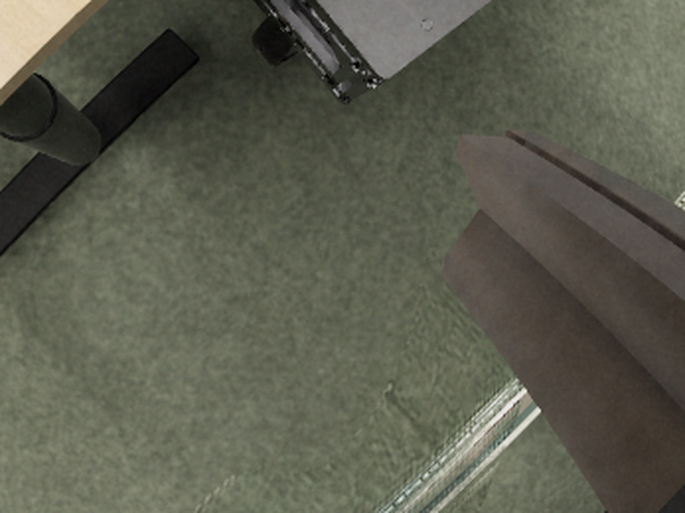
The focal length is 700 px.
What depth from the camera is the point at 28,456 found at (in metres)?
0.883

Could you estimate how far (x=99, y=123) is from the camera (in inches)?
33.40

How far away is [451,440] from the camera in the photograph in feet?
3.360

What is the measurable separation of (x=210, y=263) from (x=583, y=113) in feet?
1.999

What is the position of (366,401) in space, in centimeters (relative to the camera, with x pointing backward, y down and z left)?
(-98.8, 20.5, -3.6)

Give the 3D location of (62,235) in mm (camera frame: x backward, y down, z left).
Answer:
(-877, -33, 368)

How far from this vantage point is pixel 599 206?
0.070 m

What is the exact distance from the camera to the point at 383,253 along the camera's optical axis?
3.212 feet

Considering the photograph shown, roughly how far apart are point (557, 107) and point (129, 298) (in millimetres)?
687

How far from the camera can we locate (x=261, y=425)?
3.137 feet

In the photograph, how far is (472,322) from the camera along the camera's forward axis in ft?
3.337

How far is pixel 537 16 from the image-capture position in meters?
1.012

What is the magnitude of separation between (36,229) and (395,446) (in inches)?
23.44

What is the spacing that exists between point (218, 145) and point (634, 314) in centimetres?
89.3

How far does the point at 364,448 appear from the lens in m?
0.993

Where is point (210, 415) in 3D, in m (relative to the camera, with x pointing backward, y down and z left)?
(-0.939, 0.219, 0.181)
